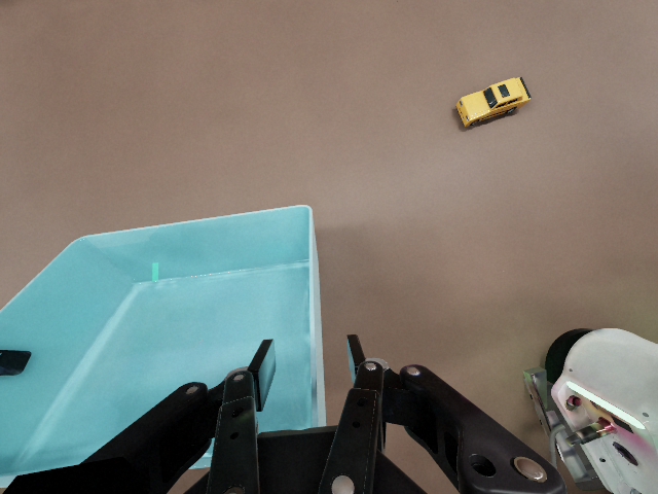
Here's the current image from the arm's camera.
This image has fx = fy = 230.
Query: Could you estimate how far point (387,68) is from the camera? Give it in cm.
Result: roughly 42.6 cm
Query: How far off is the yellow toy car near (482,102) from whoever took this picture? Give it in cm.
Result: roughly 38.4 cm
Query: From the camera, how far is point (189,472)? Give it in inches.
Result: roughly 14.7 in
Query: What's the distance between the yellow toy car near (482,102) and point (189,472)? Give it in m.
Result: roughly 0.792 m
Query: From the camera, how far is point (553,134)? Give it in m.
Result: roughly 0.402 m
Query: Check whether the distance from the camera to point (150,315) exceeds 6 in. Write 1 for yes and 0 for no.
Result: 1
